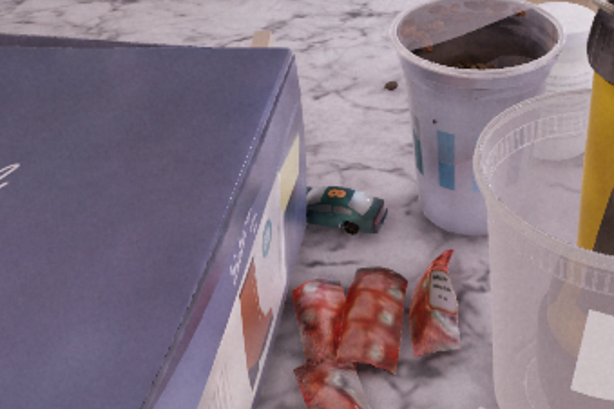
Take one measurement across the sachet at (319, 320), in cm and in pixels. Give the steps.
Actual size ≈ 2.3 cm
Endpoints: (299, 324), (341, 317)
Size in the image = sqrt((341 - 299)^2 + (324 - 317)^2) = 43 px
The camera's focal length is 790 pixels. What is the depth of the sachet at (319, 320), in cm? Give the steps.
Distance = focal length * actual size / size in the image = 790 * 2.3 / 43 = 42.3 cm
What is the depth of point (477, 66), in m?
0.485
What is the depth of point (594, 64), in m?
0.281
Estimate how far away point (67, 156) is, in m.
0.355
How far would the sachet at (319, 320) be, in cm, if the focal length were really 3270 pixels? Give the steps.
Distance = focal length * actual size / size in the image = 3270 * 2.3 / 43 = 174.9 cm
